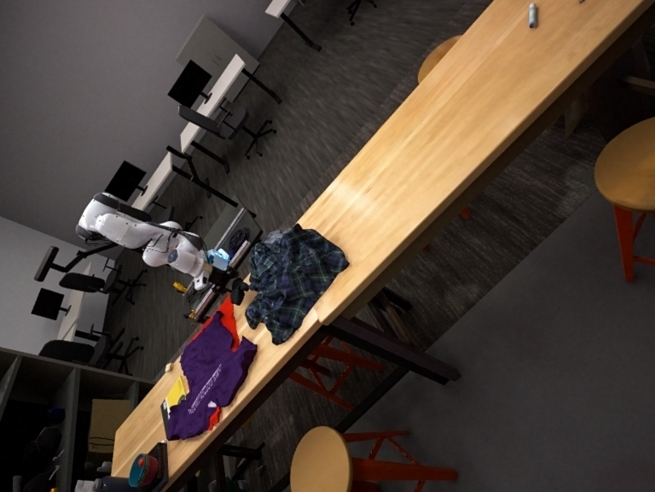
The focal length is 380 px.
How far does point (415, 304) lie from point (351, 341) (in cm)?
91.8

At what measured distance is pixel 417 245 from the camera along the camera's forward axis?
1353 mm

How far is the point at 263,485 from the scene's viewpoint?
2.63 metres

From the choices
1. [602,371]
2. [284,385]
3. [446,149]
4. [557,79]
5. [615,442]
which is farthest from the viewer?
[284,385]

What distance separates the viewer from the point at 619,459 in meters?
1.43

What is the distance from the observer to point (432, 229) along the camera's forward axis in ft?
4.37

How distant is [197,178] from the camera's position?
7.120ft

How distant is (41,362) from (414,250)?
264.3 centimetres

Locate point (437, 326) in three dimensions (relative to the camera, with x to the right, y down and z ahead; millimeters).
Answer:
(633, 462, 2204)

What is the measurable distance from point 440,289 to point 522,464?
0.95m

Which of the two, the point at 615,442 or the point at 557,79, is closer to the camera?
the point at 557,79

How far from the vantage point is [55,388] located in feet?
8.96

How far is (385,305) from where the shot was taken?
2.08m

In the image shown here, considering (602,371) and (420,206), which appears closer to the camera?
(420,206)

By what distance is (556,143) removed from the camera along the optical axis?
7.098 feet

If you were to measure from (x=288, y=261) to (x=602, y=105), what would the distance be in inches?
63.23

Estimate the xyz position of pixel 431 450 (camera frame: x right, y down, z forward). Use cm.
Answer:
(52.1, 102.7, 193.3)

